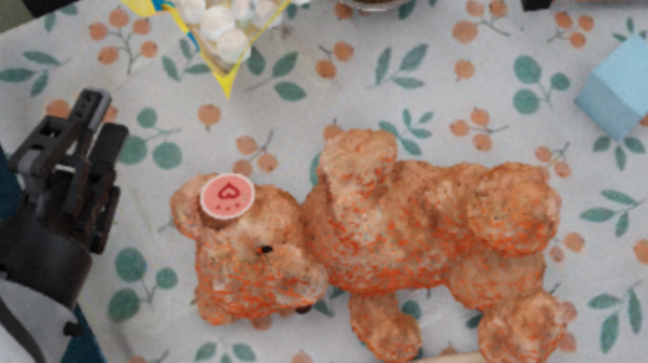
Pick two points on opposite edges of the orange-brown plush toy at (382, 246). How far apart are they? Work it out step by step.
Actual span ≈ 35.0 cm
Opposite edges: (171, 199), (543, 283)
Apparent span = √((543 - 171)² + (283 - 199)²) = 381 px
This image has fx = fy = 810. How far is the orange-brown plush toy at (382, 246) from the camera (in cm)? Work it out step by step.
Distance = focal length · actual span / apparent span = 810 · 35.0 / 381 = 74.4 cm
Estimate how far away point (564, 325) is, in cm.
73.4
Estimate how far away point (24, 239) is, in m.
0.57
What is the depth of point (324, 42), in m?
0.91
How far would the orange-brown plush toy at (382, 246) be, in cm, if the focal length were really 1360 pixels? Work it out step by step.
Distance = focal length · actual span / apparent span = 1360 · 35.0 / 381 = 124.9 cm
